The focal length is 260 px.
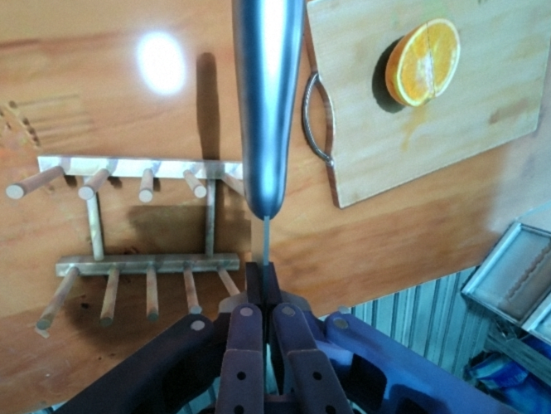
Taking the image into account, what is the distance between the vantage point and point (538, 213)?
565 mm

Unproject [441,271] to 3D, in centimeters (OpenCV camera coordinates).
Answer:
(28.6, 11.6, 52.6)

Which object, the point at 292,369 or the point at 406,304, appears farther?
the point at 406,304

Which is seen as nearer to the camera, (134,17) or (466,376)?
(134,17)

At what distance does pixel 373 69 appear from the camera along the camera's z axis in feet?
1.05

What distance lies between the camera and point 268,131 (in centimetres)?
8.7

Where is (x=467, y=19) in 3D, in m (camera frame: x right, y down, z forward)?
(0.215, -0.220, 0.347)

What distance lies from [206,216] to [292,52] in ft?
0.83

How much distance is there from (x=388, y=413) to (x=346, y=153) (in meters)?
0.29

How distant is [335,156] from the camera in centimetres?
34.2

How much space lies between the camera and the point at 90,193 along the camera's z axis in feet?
0.55

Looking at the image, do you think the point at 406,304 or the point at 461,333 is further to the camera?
the point at 461,333

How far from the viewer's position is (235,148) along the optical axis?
1.003 feet

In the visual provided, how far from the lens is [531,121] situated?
44.7 centimetres

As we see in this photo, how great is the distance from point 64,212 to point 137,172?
9.7 cm

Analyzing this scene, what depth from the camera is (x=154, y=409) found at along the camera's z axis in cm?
7.6

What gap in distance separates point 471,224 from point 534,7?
0.999ft

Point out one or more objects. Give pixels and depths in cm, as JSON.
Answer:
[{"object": "cut orange", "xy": [400, 70], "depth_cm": 28.8}, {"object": "wooden dish rack", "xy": [91, 169], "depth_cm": 23.7}, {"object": "orange wedge", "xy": [443, 48], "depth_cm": 30.2}]
